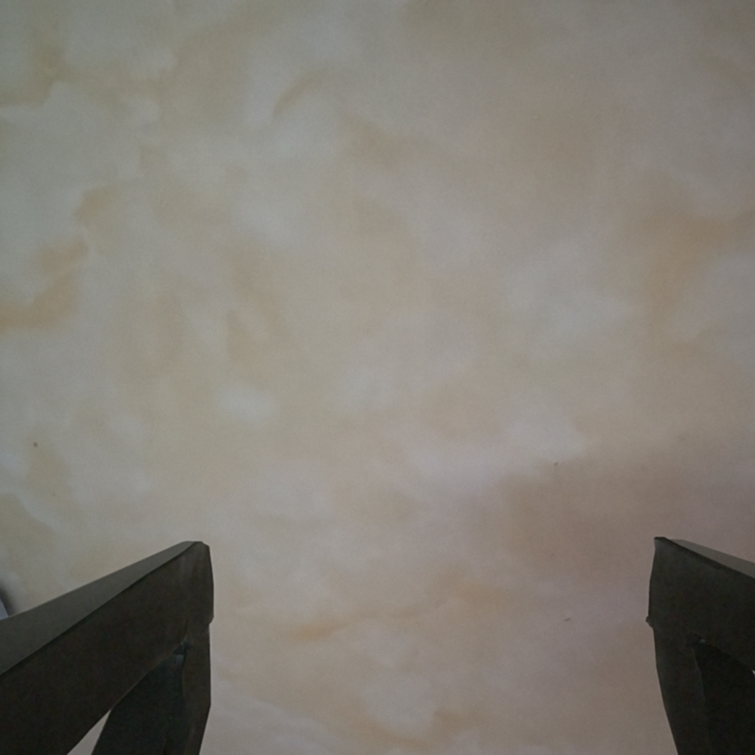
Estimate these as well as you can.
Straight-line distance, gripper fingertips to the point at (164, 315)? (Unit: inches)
about 4.7 in
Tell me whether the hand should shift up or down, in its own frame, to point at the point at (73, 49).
up
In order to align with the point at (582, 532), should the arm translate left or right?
right
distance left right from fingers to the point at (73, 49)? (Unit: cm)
7.5 cm to the left
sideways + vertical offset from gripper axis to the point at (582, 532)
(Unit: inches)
2.0 in to the right and 2.0 in down
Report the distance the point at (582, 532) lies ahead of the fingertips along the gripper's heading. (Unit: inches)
about 3.8 in
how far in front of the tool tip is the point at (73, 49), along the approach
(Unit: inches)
about 3.6 in
